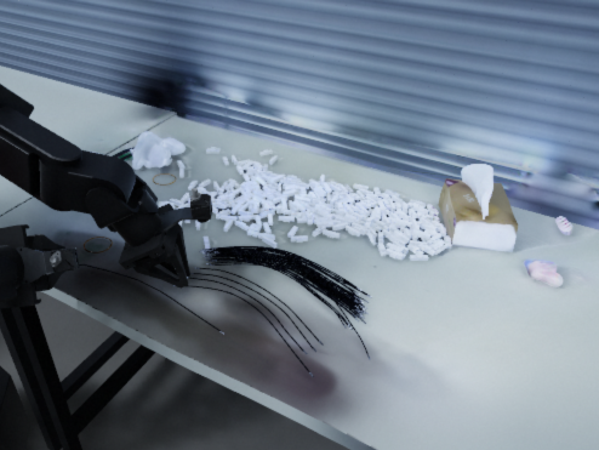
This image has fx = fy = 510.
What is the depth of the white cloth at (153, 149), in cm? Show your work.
Real size ≈ 11.8 cm
Opposite edges: (129, 151), (185, 147)
Size in the image = sqrt((185 - 129)^2 + (151 - 147)^2) = 56 px
Distance = focal length * real size / size in the image = 510 * 11.8 / 56 = 107.5 cm
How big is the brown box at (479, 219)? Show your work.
Real size ≈ 15.1 cm
Opposite edges: (462, 168), (489, 249)
Size in the image = sqrt((489 - 462)^2 + (249 - 168)^2) = 85 px
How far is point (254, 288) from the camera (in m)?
0.762
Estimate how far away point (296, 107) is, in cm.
116.5
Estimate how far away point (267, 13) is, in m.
1.084
